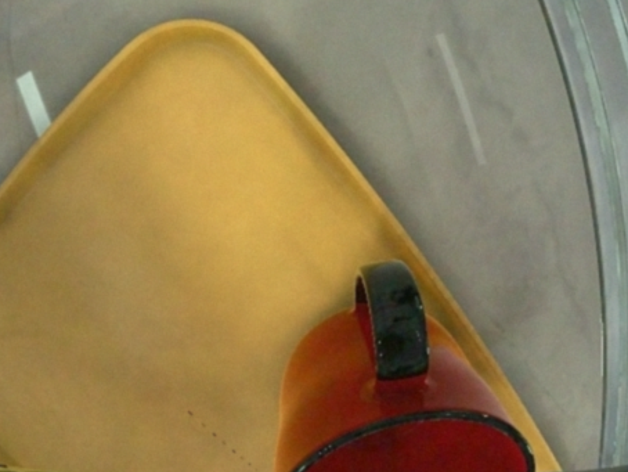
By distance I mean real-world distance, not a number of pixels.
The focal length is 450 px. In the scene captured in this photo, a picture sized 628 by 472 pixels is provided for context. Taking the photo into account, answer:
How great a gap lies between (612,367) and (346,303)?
179 mm

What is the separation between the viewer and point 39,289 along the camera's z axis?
0.605ft

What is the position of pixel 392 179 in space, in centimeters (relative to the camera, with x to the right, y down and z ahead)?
(3.3, -2.4, 18.9)

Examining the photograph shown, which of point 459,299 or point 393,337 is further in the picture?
point 459,299

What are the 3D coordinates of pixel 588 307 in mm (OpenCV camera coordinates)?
(151, 38, 214)

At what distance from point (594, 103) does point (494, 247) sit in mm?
93

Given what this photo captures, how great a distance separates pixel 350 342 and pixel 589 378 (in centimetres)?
17.3

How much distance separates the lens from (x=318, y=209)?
183mm

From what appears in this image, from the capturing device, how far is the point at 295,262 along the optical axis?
0.619 ft

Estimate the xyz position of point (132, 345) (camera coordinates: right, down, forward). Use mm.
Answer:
(-85, 51, 195)

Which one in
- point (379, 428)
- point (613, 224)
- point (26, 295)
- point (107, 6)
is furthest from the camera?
point (613, 224)

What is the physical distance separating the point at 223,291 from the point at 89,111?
0.312 ft

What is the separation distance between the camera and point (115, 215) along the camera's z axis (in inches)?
7.01

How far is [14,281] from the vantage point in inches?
7.18

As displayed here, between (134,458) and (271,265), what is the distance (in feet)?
0.45

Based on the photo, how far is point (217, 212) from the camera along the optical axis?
181 mm

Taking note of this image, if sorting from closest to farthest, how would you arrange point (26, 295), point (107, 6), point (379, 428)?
point (379, 428) → point (107, 6) → point (26, 295)

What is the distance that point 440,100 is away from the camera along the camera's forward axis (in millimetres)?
181

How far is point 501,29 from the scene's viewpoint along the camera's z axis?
0.571 feet

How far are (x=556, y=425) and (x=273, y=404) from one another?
17.7cm

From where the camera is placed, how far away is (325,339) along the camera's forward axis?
0.17m

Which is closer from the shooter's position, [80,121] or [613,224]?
[80,121]

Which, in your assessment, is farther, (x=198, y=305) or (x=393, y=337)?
(x=198, y=305)
